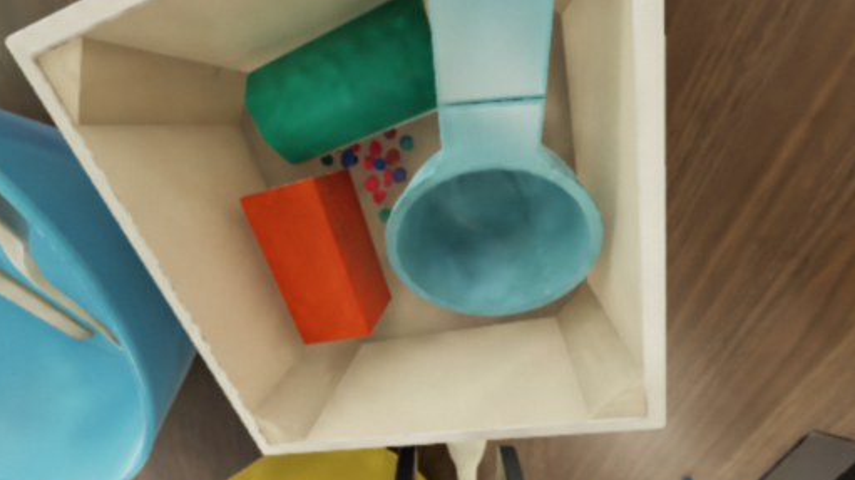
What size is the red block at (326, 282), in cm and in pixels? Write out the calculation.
Physical size ≈ 5.9 cm
Endpoints: (293, 182), (345, 339)
Size in the image = √((345 - 293)² + (339 - 182)²) = 165 px
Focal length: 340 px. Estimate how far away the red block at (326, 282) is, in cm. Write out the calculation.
Depth = focal length × physical size / size in the image = 340 × 5.9 / 165 = 12.2 cm
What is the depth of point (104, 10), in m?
0.069
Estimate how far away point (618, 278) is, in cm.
9.4
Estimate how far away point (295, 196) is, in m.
0.109
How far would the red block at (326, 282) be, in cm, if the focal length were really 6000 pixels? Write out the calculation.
Depth = focal length × physical size / size in the image = 6000 × 5.9 / 165 = 214.5 cm
